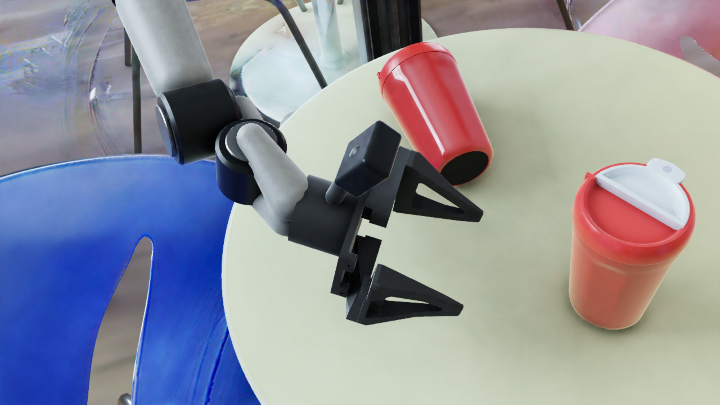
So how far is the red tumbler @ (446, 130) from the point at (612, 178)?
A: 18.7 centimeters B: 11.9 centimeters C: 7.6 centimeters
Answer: A
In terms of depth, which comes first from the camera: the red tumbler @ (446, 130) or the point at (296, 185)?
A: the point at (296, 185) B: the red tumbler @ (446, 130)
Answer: A
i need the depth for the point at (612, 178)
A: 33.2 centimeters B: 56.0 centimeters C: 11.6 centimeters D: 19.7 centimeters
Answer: B
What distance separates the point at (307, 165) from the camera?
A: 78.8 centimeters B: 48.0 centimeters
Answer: A
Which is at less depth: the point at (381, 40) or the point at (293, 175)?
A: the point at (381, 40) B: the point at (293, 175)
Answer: B
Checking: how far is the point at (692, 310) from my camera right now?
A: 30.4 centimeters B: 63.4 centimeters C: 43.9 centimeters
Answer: B
